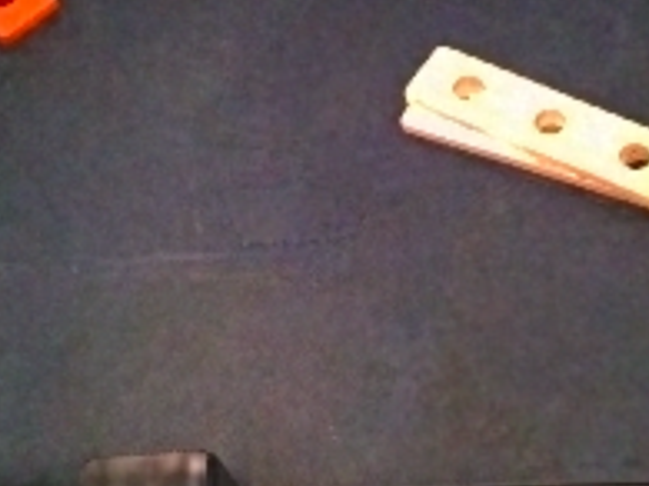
Give the depth of the wooden strip @ (510, 104) relative to the camera. Answer in cm.
=> 67.4 centimetres
distance camera pixel (394, 274)
Answer in cm.
=> 64.7 centimetres
Distance from pixel (341, 441) to the wooden strip @ (510, 104) (cm)?
=> 15.2 centimetres
How far off is pixel (331, 88) from whoever took this picture (cm)?
=> 70.4 centimetres
Distance from pixel (114, 14) to pixel (128, 447) (cm)?
=> 21.0 centimetres
If you stretched a string from pixel (331, 88) straight to pixel (161, 251), how long would it be (cm)?
=> 9.9 centimetres
